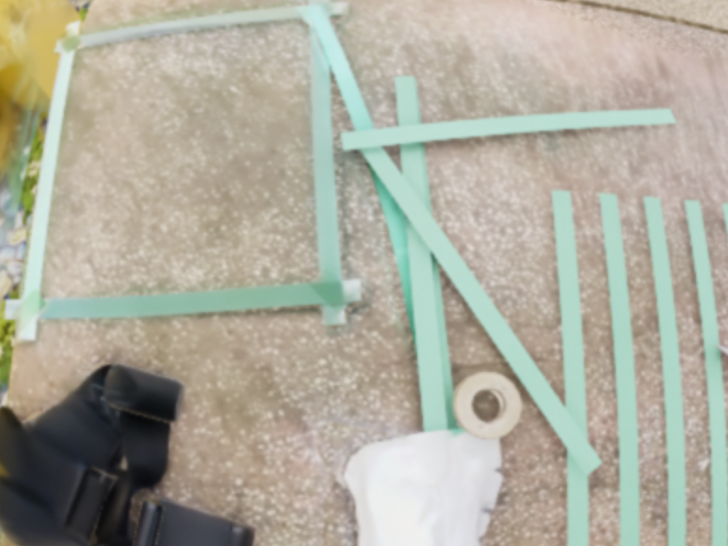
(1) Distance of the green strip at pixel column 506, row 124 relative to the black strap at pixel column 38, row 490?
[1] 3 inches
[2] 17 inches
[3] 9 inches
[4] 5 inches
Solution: 2
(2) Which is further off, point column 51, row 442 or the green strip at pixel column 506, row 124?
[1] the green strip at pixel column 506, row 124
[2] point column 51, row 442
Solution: 1
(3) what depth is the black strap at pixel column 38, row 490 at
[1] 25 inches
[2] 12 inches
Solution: 2
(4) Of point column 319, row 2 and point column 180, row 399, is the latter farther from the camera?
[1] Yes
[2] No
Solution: 2
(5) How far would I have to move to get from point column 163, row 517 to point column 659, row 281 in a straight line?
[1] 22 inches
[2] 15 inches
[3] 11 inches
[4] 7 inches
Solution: 2
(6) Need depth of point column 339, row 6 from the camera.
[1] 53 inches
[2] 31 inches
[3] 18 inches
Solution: 3
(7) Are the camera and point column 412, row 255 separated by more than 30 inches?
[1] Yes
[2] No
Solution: 2
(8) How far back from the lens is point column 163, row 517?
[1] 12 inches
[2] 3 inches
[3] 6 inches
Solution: 1
